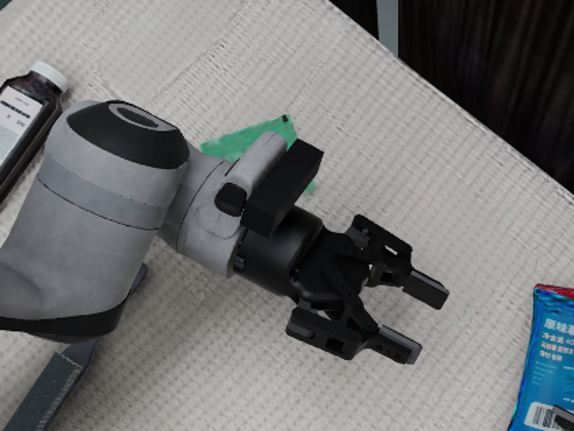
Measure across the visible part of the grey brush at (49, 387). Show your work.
Actual size ≈ 3.6 cm
Edge pixels: (36, 379), (67, 399)
Size in the image = √((67 - 36)² + (399 - 379)²) = 37 px
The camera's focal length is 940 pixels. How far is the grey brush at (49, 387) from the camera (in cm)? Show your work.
Distance from the camera = focal length · actual size / size in the image = 940 · 3.6 / 37 = 91.5 cm
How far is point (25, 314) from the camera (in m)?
0.636
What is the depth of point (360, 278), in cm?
77.6
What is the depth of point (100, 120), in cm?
66.4
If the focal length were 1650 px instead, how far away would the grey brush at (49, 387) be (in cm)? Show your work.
Distance from the camera = focal length · actual size / size in the image = 1650 · 3.6 / 37 = 160.5 cm
